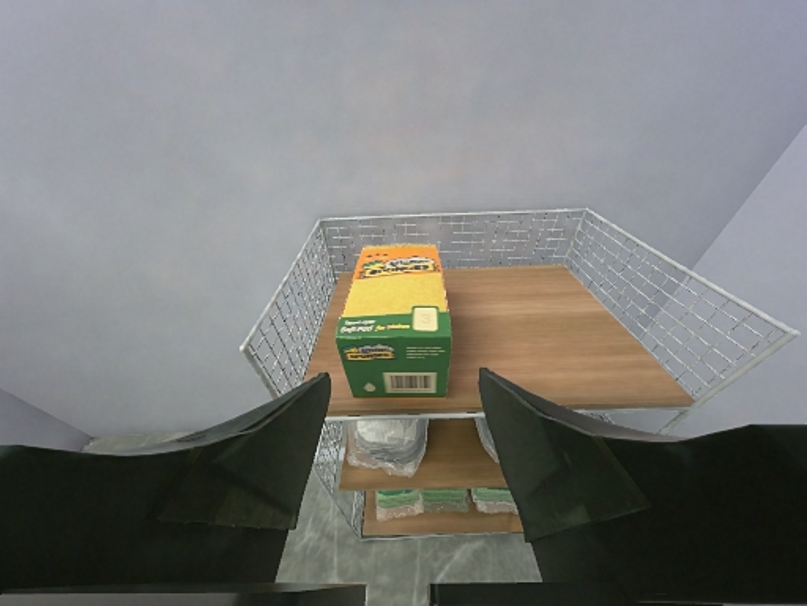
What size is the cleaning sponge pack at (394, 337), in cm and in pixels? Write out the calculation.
Actual size ≈ 13.2 cm
Endpoints: (394, 245), (394, 399)
Size in pixels = 399 − 245 = 154 px
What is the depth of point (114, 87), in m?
0.222
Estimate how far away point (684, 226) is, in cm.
33.1
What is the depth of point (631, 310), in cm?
42.2
